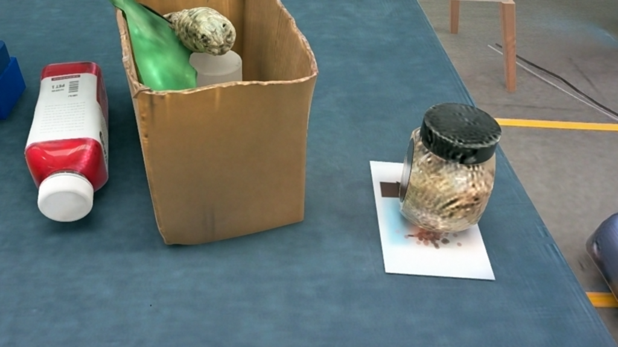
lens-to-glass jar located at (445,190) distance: 41.2 centimetres
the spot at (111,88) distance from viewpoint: 59.6 centimetres
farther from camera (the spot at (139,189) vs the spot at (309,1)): the spot at (309,1)
